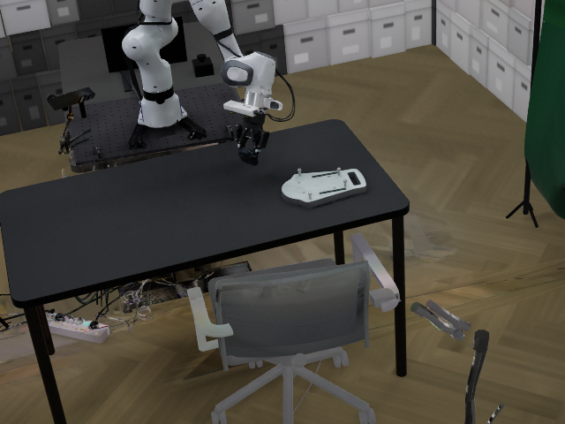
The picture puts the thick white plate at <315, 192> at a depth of 11.1 feet.
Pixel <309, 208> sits 10.9 feet from the camera.
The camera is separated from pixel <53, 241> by 10.8 feet.
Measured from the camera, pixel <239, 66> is 11.1 feet away.
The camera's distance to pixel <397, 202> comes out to 10.9 feet.
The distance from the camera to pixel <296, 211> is 10.9 feet.
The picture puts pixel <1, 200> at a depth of 11.6 feet.
